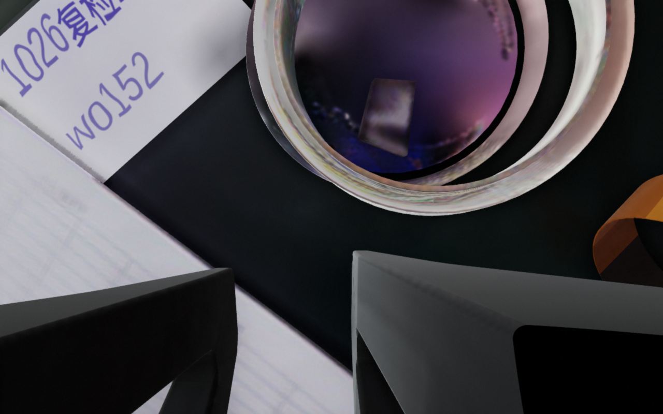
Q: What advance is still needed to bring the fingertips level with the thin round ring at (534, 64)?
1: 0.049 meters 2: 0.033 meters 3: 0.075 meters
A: 3
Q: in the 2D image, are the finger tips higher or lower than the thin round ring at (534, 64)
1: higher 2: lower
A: 2
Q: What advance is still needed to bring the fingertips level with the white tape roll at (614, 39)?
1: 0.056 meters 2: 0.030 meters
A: 1
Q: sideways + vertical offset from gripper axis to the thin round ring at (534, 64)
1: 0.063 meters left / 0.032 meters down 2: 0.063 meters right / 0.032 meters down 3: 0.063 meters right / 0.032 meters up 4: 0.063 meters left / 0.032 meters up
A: 3
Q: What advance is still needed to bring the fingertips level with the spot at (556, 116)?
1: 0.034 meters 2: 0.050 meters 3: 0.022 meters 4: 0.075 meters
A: 4
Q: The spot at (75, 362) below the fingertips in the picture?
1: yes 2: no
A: 1
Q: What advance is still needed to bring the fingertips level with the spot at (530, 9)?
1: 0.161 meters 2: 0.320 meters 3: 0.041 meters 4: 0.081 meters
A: 4
